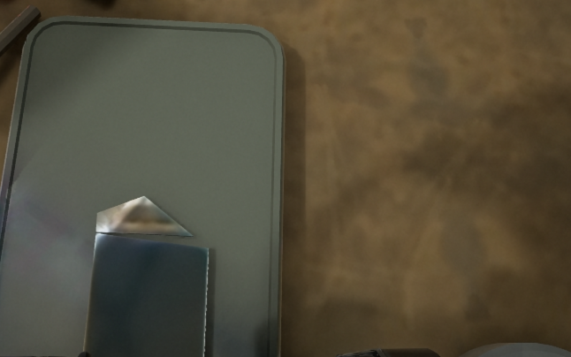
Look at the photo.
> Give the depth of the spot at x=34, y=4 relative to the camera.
19.5 cm
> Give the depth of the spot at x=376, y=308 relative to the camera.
18.1 cm
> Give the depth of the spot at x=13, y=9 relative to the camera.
19.4 cm
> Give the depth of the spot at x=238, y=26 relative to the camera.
18.4 cm
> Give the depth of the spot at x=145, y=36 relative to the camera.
18.1 cm
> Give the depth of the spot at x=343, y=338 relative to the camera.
17.8 cm
